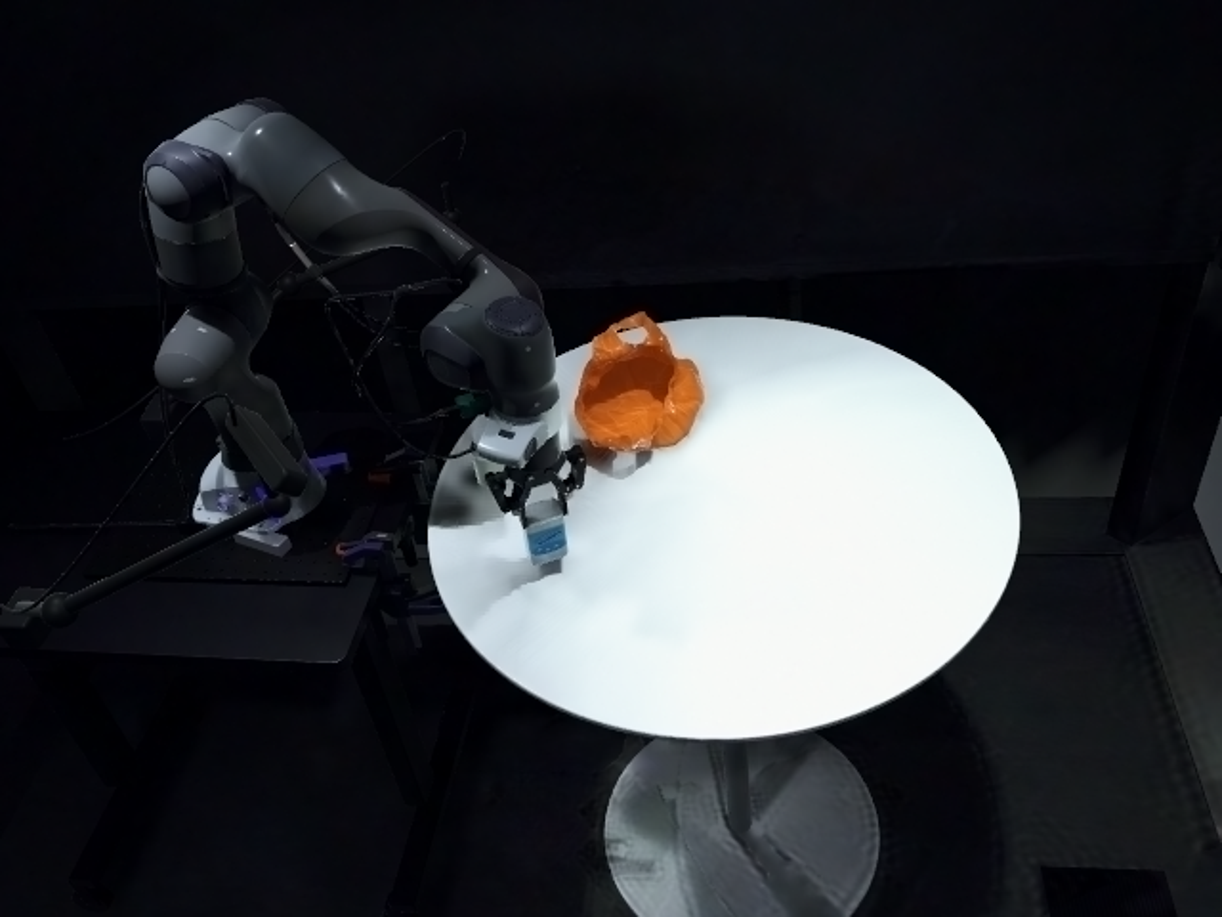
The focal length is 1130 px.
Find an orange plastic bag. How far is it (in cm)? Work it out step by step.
Pixel: (657, 396)
Endpoints: (591, 349), (680, 441)
Size in pixels = sqrt((680 - 591)**2 + (441 - 349)**2) = 128 px
Real size ~ 20.6 cm
Distance from the camera = focal length * real size / size in pixels = 1130 * 20.6 / 128 = 181.9 cm
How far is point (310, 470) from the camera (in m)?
1.88
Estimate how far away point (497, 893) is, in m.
2.41
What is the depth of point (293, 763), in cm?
272.1
